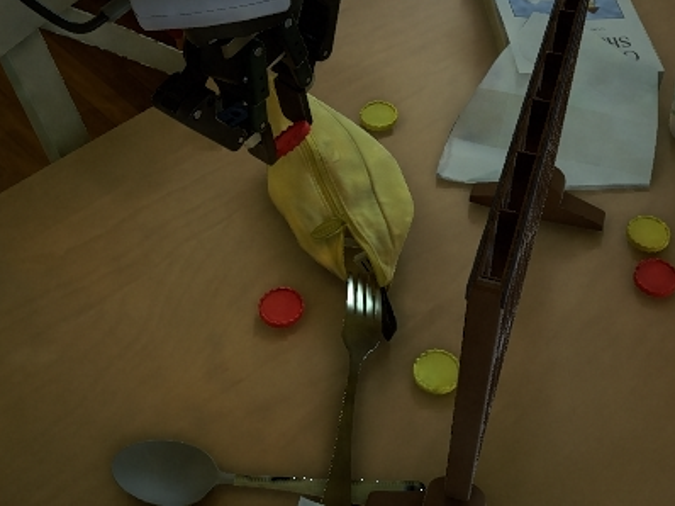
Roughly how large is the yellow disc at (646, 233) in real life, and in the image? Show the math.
Actual size ≈ 3.2 cm
Endpoints: (628, 224), (668, 244)
Size in pixels = √((668 − 628)² + (244 − 224)²) = 45 px
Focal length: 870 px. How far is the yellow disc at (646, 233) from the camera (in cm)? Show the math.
Distance from the camera = focal length × actual size ÷ size in pixels = 870 × 3.2 ÷ 45 = 61.9 cm
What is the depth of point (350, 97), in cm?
75.6
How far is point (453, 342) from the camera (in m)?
0.60
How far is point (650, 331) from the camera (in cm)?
60.4
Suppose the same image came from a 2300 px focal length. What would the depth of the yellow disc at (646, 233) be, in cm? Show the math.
Distance from the camera = focal length × actual size ÷ size in pixels = 2300 × 3.2 ÷ 45 = 163.6 cm
